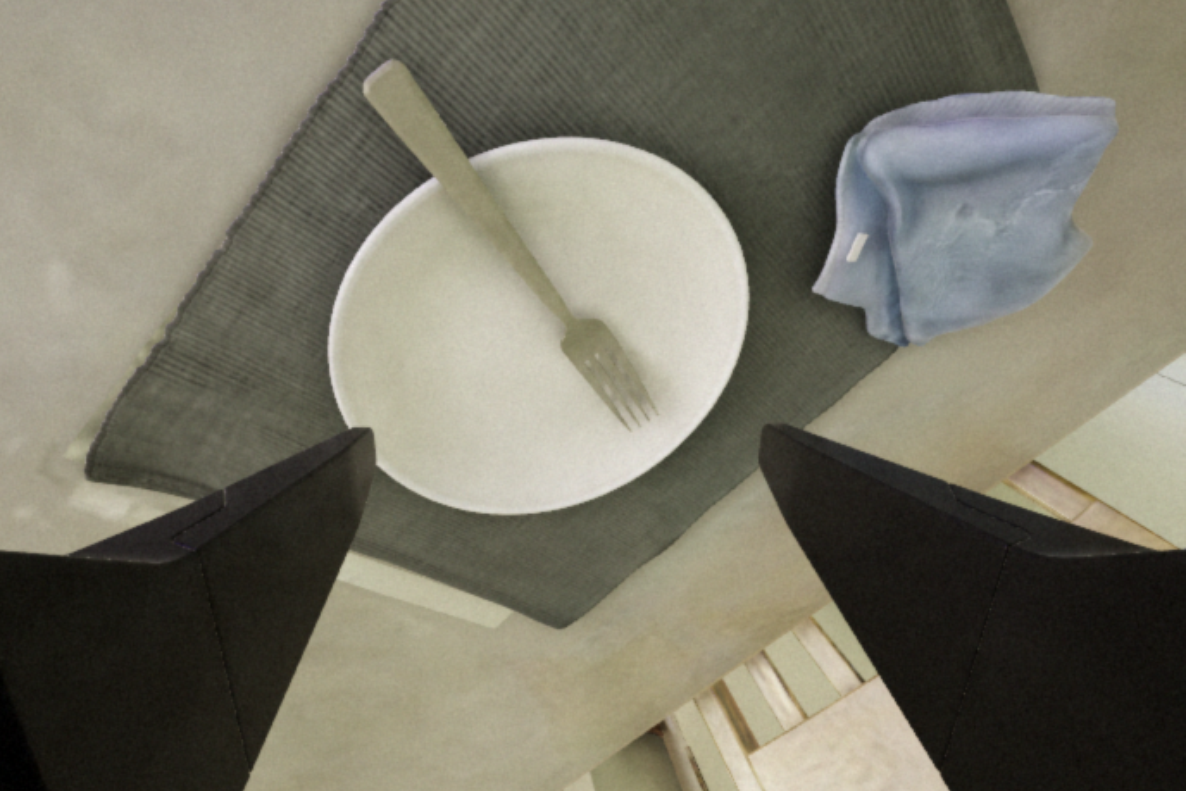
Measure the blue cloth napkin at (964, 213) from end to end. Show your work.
Actual size ≈ 12.4 cm
Edge pixels: (836, 185), (1092, 241)
Apparent size = √((1092 − 836)² + (241 − 185)²) = 262 px
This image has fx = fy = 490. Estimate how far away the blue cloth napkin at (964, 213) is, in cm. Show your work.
Depth = focal length × actual size ÷ apparent size = 490 × 12.4 ÷ 262 = 23.2 cm
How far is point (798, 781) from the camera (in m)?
0.459
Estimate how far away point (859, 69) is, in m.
0.220
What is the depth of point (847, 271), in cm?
24.8
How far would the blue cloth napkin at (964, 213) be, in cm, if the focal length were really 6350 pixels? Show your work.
Depth = focal length × actual size ÷ apparent size = 6350 × 12.4 ÷ 262 = 300.5 cm
